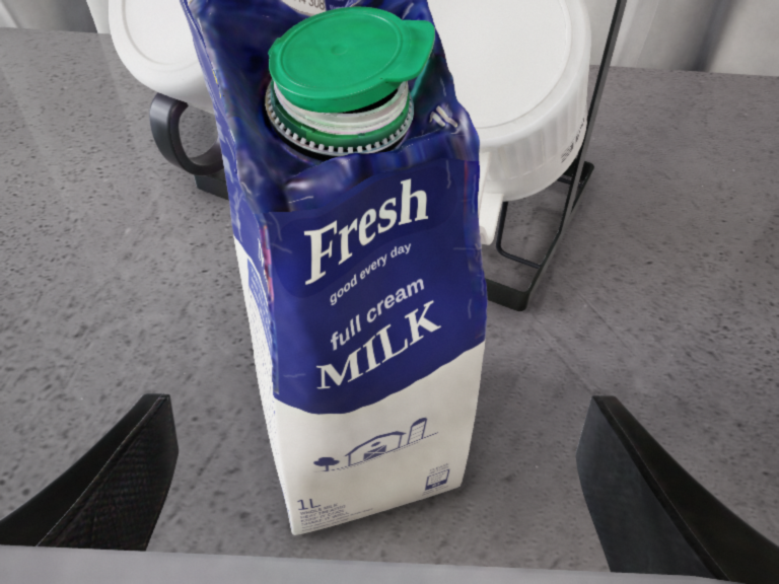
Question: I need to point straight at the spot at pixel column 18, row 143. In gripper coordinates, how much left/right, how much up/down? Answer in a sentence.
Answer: To line the gripper up with the spot at pixel column 18, row 143 in its own frame, it should move 25.3 centimetres left and 3.4 centimetres down.

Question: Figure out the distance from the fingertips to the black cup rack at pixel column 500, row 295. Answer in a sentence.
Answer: From the end effector fingertips to the black cup rack at pixel column 500, row 295 it is 19.8 centimetres.

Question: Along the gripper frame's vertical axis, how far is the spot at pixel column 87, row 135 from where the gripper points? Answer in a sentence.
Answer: In the tool frame, the vertical correction needed to align with the spot at pixel column 87, row 135 is 3.1 centimetres down.

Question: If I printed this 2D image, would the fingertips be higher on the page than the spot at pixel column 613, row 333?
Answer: No.

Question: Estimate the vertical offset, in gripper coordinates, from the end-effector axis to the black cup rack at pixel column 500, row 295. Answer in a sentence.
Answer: The up/down move of the end effector in its own frame that lines it up with the black cup rack at pixel column 500, row 295 is 7.0 centimetres down.

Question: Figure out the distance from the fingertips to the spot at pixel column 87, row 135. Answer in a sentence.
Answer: From the end effector fingertips to the spot at pixel column 87, row 135 it is 38.8 centimetres.

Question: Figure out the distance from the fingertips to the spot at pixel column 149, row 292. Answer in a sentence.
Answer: From the end effector fingertips to the spot at pixel column 149, row 292 it is 23.5 centimetres.

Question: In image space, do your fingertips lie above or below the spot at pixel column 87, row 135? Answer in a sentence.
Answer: The fingertips appear below the spot at pixel column 87, row 135 in the frame.

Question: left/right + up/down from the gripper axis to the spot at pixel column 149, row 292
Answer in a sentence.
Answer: To line the gripper up with the spot at pixel column 149, row 292 in its own frame, it should move 12.8 centimetres left and 7.3 centimetres down.

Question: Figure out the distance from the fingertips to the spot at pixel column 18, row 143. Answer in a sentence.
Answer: From the end effector fingertips to the spot at pixel column 18, row 143 it is 40.5 centimetres.

